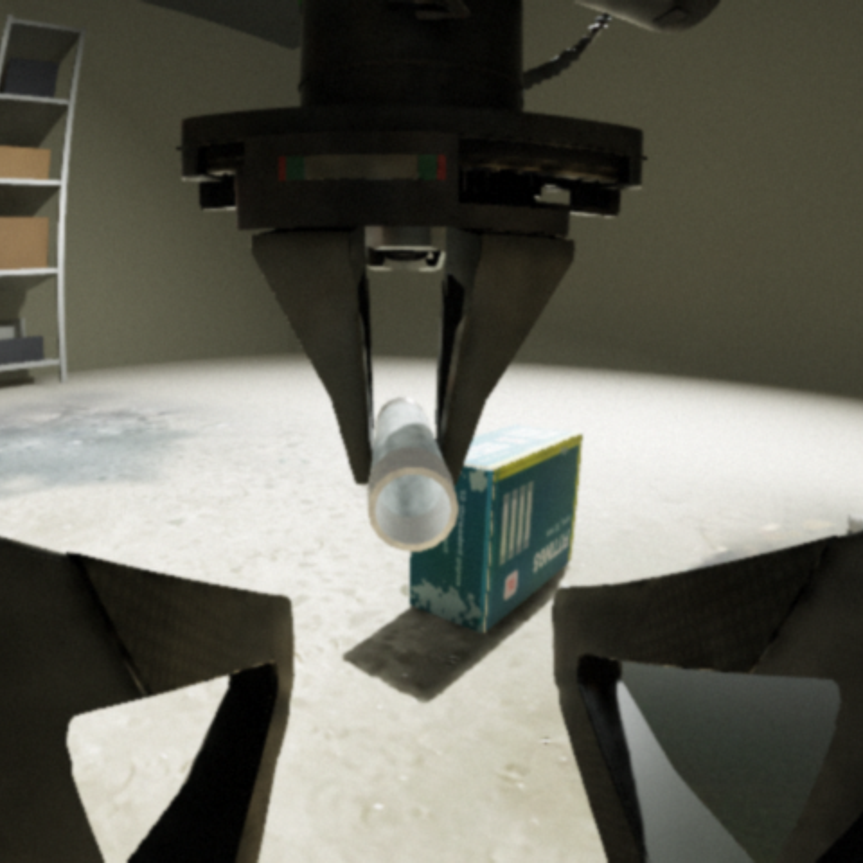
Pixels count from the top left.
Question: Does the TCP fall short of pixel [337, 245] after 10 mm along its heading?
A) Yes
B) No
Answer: A) Yes

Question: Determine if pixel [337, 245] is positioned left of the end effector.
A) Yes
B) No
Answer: A) Yes

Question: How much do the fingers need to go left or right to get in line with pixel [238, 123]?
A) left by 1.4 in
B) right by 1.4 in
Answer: A) left by 1.4 in

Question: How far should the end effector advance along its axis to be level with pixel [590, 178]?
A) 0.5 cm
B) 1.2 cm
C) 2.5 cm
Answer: C) 2.5 cm

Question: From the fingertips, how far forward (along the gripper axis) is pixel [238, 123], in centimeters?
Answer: 1.5 cm

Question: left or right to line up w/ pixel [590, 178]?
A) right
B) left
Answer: A) right

